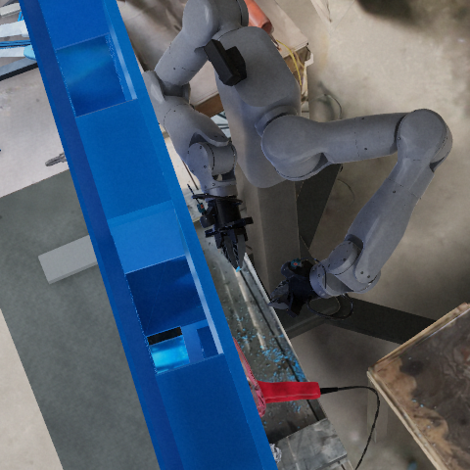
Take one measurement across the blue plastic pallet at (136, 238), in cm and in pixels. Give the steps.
Physical span ≈ 15.5 cm
Edge pixels: (95, 253), (191, 220)
Apparent span = √((191 − 95)² + (253 − 220)²) = 102 px
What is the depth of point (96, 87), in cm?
282.6
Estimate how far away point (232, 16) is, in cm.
316.0
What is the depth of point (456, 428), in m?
3.470
